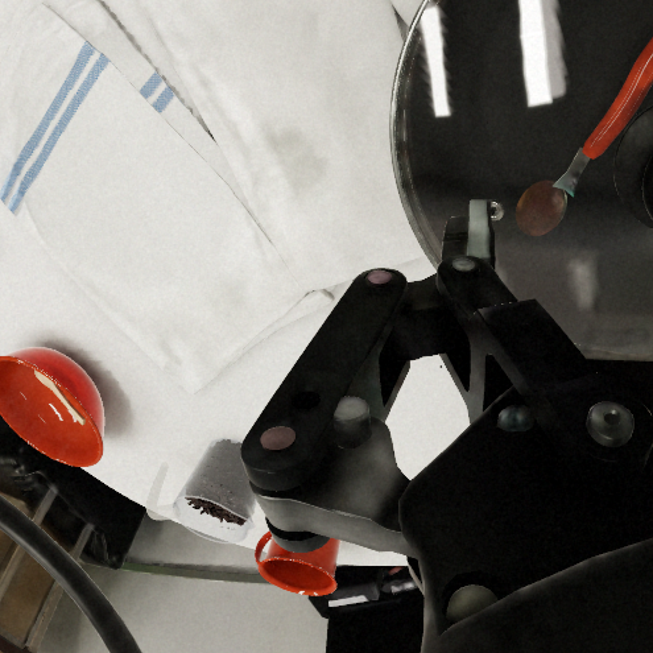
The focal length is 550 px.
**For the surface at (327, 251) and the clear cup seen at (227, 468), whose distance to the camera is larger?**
The clear cup seen at (227, 468).

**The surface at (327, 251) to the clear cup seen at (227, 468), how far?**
Around 25.9 centimetres.

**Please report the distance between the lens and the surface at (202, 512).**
Around 55.4 centimetres.

